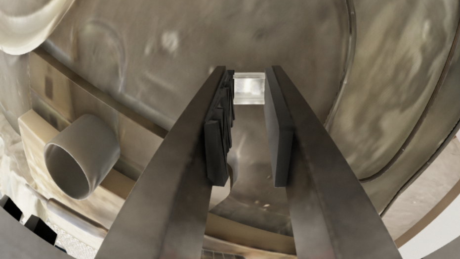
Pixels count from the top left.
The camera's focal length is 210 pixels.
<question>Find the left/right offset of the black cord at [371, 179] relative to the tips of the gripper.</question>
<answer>right: 0.107 metres</answer>
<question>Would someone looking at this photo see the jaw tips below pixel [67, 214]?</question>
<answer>no</answer>
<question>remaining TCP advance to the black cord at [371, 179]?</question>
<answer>about 0.026 metres</answer>
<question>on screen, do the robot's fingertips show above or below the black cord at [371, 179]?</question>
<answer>above</answer>
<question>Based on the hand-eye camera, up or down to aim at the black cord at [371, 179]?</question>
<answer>down</answer>
